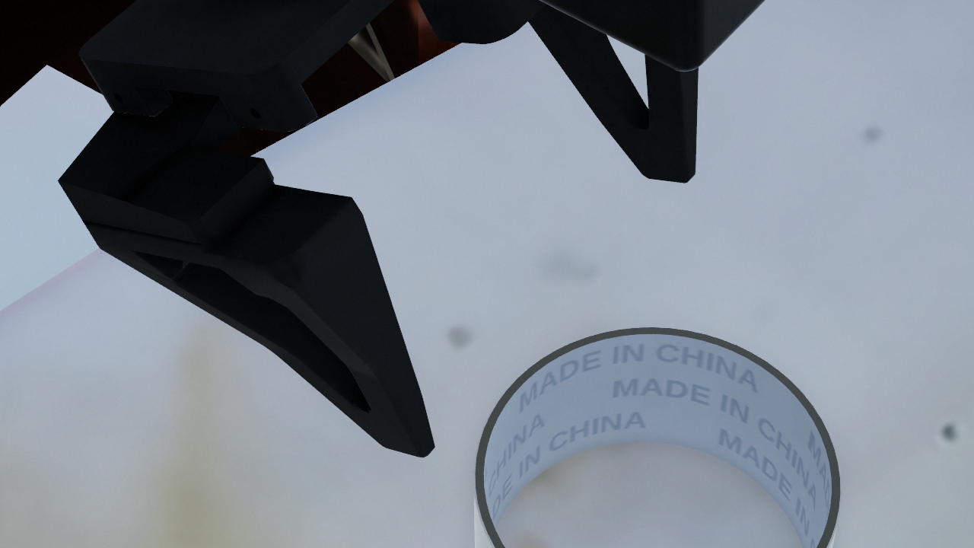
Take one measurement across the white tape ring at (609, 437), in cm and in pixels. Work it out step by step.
True span ≈ 7.8 cm
Opposite edges: (479, 437), (830, 437)
Span in pixels = 830 − 479 = 351 px
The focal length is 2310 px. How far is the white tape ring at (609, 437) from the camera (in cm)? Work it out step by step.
Depth = focal length × true span ÷ span in pixels = 2310 × 7.8 ÷ 351 = 51.3 cm
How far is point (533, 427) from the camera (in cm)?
54.0
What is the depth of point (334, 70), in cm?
130.4
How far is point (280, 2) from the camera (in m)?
0.43
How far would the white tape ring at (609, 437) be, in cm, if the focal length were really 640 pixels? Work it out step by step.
Depth = focal length × true span ÷ span in pixels = 640 × 7.8 ÷ 351 = 14.2 cm
